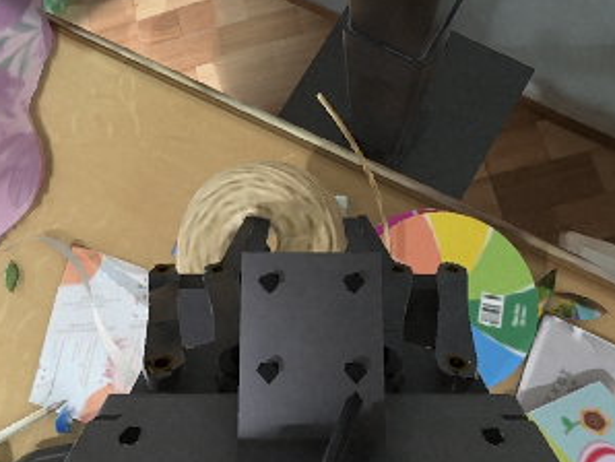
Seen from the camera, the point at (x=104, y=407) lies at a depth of 0.092 meters.
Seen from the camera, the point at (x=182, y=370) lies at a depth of 0.110 meters.
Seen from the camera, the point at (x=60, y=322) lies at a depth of 0.413 meters.
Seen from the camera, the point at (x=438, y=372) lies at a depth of 0.110 meters.
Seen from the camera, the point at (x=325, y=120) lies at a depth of 1.178 meters.
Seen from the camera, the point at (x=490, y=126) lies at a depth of 1.119 meters.
